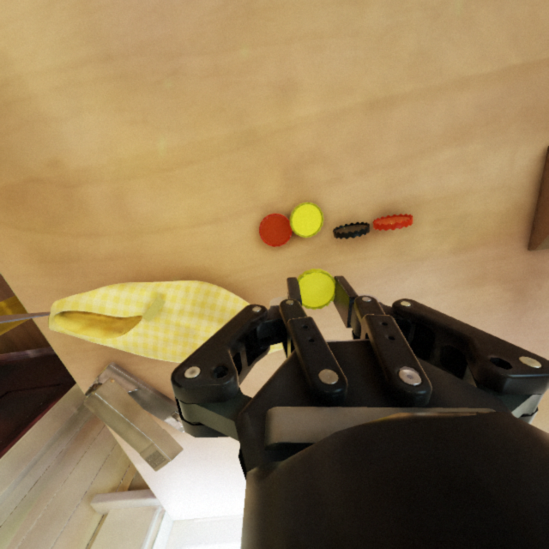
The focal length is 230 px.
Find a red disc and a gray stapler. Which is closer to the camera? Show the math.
Red disc: at (278, 223), depth ≈ 21.4 cm
Gray stapler: at (130, 394), depth ≈ 29.8 cm
Comparison: 21.4 < 29.8
Closer: red disc
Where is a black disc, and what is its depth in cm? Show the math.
Pixel: (358, 226)
Edge pixels: (333, 233), (369, 228)
Apparent size = √((369 − 333)² + (233 − 228)²) = 36 px
Real size ≈ 3.0 cm
Depth = focal length × real size ÷ apparent size = 230 × 3.0 ÷ 36 = 19.2 cm
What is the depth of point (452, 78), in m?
0.18
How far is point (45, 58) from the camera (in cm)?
17.4
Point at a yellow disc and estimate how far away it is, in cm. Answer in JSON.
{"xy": [322, 291], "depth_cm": 16.9}
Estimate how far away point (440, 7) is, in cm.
16.1
